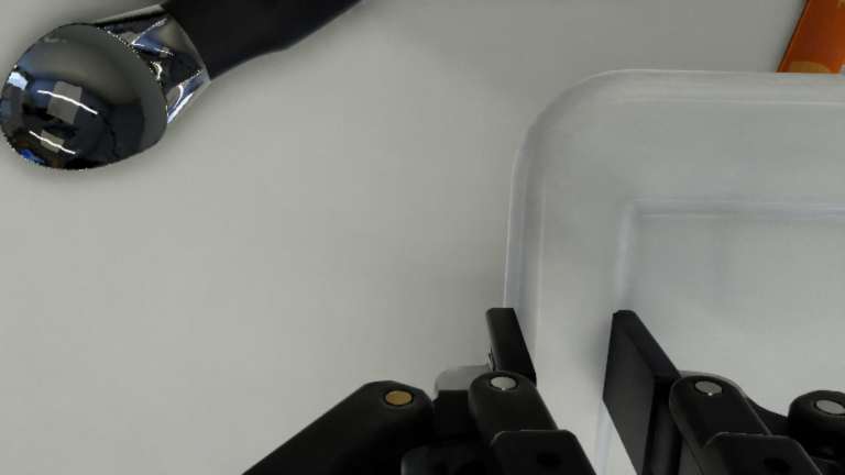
For the fingertips to be even with the ice cream scoop located at (85,88), the arm must advance 8.9 cm.
In the tool frame, the up-or-down offset from the tool line to the ice cream scoop located at (85,88) is 5.4 cm up.
To line the gripper up with the ice cream scoop located at (85,88), it needs to move 14.6 cm to the left.
